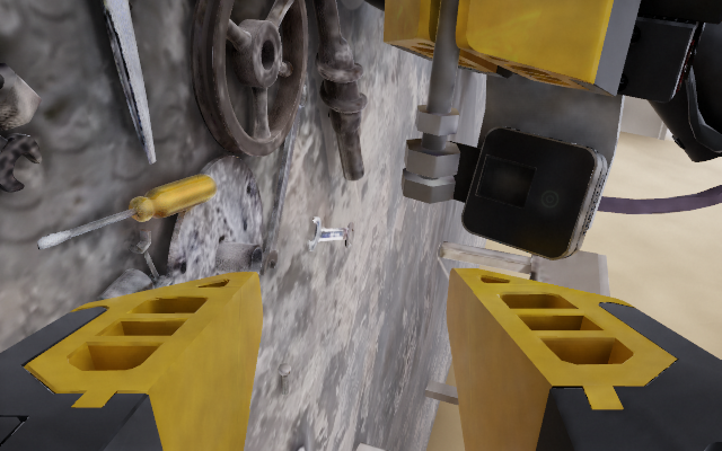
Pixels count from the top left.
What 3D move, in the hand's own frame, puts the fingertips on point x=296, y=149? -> Left 2.4 inches / down 5.8 inches / forward 16.3 inches
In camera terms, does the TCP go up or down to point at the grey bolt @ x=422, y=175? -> Up
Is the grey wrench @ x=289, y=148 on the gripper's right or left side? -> Left
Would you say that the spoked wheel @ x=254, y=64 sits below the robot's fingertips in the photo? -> No
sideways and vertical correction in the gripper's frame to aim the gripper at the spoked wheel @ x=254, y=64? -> Left 2.9 inches / down 1.5 inches
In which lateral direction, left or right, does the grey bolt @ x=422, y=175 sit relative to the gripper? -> Right
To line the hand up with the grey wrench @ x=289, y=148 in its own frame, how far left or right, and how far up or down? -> Left 2.5 inches / down 5.2 inches
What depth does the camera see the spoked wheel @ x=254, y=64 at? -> 16.6 inches
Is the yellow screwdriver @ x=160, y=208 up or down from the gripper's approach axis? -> Down
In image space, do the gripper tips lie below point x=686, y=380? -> No
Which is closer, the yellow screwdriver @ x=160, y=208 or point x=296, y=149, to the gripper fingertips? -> The yellow screwdriver
